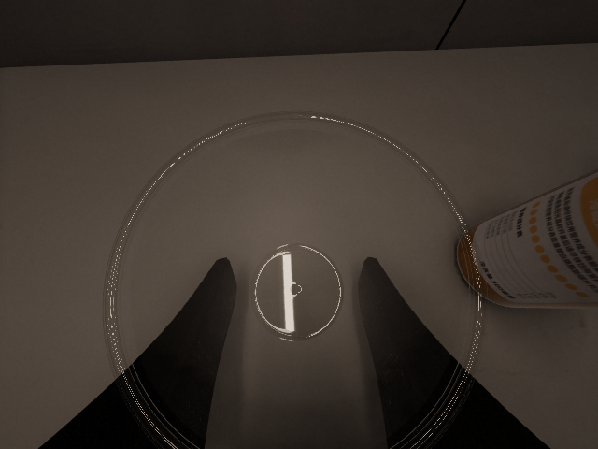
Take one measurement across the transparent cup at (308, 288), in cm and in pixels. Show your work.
Actual size ≈ 7.0 cm
Edges: (128, 288), (463, 288)
Apparent size = 463 − 128 = 335 px
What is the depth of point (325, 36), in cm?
18.9
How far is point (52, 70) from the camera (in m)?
0.189
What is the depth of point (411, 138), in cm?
16.9
